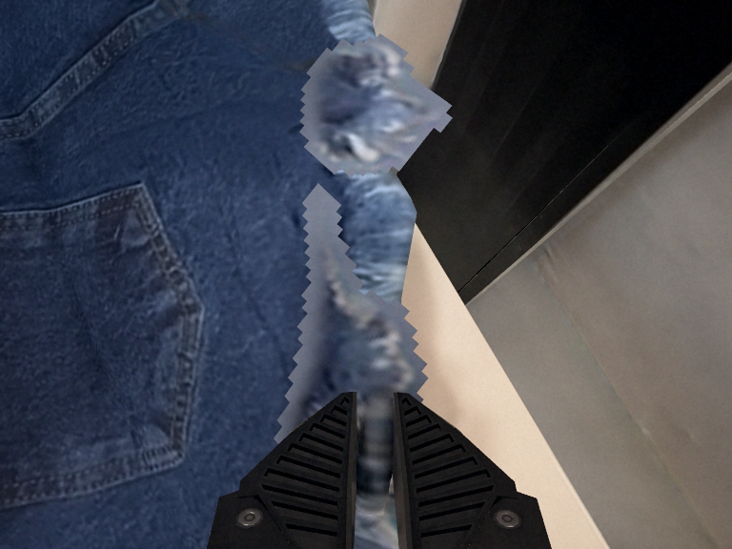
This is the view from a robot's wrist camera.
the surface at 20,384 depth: 25 cm
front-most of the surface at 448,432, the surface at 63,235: the surface at 448,432
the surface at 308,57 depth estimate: 22 cm
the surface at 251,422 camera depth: 21 cm
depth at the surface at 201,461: 23 cm
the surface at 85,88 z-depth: 27 cm
